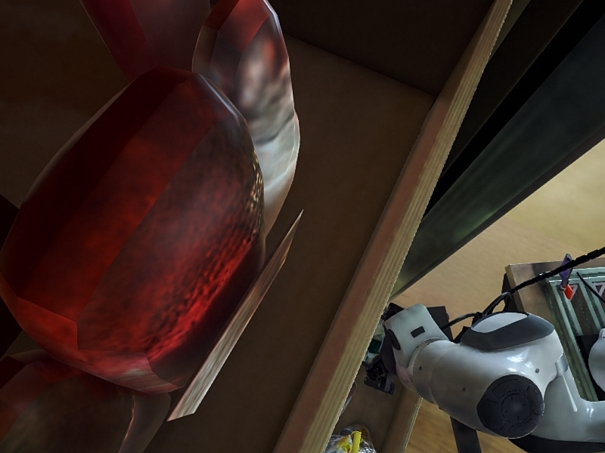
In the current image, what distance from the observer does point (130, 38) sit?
0.190 metres

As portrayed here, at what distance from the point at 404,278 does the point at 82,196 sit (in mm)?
692

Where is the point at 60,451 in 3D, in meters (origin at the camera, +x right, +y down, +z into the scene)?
(-0.052, 0.049, 0.082)

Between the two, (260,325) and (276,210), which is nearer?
(276,210)

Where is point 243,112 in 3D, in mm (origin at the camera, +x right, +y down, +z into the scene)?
(-17, -32, 110)

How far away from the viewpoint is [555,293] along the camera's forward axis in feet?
3.379

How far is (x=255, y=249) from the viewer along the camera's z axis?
0.107 meters

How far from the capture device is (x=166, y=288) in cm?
8.2

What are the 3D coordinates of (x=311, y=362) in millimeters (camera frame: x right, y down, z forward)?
(5, 77, 222)

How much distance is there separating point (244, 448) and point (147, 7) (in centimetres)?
22.2

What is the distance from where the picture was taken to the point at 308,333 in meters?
0.229

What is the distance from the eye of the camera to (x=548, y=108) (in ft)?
1.057

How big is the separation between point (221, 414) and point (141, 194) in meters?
0.171

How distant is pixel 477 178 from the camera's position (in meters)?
0.422

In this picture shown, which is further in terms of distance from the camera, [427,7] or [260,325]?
[427,7]

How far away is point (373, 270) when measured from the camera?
0.164m

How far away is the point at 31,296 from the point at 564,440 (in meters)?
0.601

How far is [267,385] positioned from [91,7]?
0.674 ft

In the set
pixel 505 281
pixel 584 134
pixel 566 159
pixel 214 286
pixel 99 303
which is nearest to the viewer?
pixel 99 303

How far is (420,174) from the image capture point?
17.4 cm

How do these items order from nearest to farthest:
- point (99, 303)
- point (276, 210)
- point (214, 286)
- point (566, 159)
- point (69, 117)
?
1. point (99, 303)
2. point (214, 286)
3. point (276, 210)
4. point (69, 117)
5. point (566, 159)

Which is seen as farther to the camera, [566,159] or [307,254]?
[566,159]

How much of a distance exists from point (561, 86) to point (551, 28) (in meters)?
0.048
